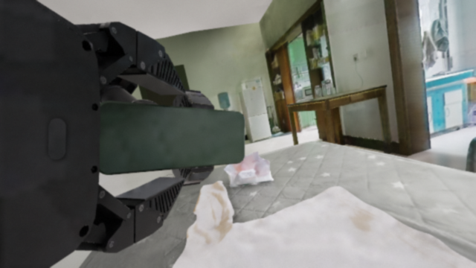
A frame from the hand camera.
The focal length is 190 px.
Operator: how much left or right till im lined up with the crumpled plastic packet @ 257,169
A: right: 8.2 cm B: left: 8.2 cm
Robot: A
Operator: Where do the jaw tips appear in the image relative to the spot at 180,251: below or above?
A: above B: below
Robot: A
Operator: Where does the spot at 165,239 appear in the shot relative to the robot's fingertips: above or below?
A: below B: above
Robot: A
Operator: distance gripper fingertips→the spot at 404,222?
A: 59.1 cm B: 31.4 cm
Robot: B
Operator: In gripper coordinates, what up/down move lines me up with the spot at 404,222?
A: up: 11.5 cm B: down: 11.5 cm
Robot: B
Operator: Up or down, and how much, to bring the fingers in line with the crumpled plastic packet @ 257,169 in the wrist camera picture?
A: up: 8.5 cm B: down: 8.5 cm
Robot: B
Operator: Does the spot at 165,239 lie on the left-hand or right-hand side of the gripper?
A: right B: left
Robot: B
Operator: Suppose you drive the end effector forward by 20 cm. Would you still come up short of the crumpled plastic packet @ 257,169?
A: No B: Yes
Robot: B
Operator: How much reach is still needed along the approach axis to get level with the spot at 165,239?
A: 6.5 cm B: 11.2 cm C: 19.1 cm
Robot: B
